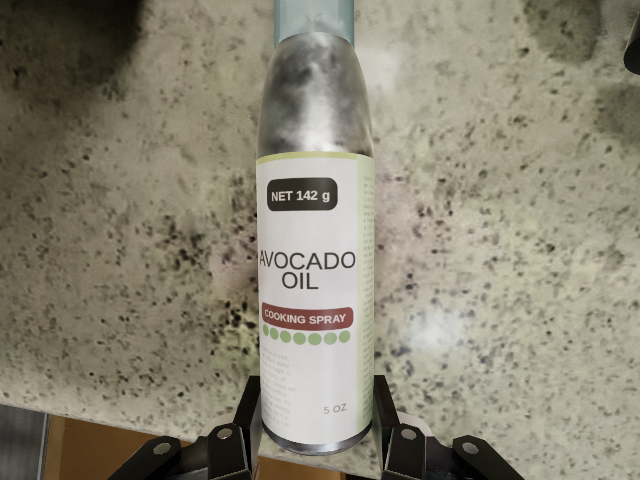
From the camera's viewpoint, is the surface at (579,453) closer in than the cooking spray container seen at (310,73)? Return JSON. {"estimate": false}
Estimate how far the cooking spray container seen at (310,73) lies from the surface at (241,171) in the physical scene. (in metres) Return JSON. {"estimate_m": 0.069}
In this picture, how far from the camera is the surface at (51,119)? (in metres) Return JSON. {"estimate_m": 0.168}
